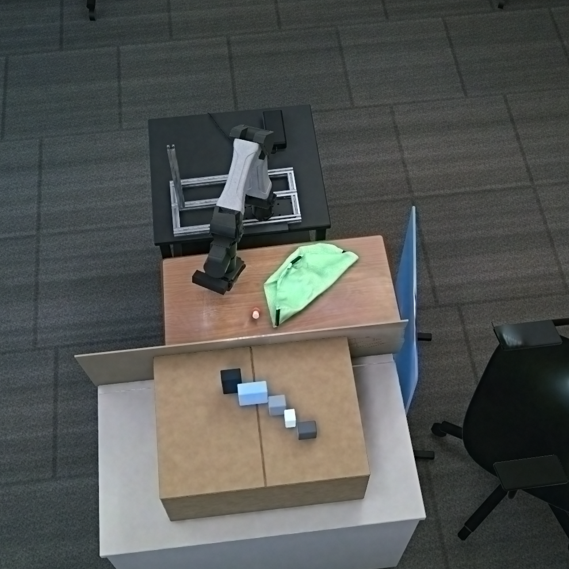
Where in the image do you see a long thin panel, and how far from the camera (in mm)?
[123,359], 2196 mm

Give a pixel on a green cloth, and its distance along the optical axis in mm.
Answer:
[331,262], 2441 mm

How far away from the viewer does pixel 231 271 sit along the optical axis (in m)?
2.26

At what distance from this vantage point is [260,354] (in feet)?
7.22

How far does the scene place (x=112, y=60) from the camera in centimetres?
387.3

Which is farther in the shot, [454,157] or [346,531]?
[454,157]

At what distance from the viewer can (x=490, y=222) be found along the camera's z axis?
3427mm

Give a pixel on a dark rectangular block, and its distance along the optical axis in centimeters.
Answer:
(229, 381), 208.4 centimeters

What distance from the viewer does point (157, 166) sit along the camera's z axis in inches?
106.02

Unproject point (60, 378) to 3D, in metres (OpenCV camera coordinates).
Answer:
(-0.807, 0.337, 3.102)

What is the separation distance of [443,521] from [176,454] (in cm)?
115.8

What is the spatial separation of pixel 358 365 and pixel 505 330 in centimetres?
41.8

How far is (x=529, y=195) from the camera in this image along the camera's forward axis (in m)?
3.49

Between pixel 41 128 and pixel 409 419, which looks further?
pixel 41 128

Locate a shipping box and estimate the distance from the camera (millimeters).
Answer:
(208, 450), 2076 millimeters

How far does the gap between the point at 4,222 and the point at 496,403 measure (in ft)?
6.75

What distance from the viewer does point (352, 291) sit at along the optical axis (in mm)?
2402

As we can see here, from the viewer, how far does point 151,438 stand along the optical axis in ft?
7.57

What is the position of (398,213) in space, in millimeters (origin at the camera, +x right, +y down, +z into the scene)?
(455, -283, 3451)

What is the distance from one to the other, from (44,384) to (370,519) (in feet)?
4.66

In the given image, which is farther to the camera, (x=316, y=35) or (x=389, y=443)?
(x=316, y=35)

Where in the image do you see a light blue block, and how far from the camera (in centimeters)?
(252, 392), 207.5 centimeters
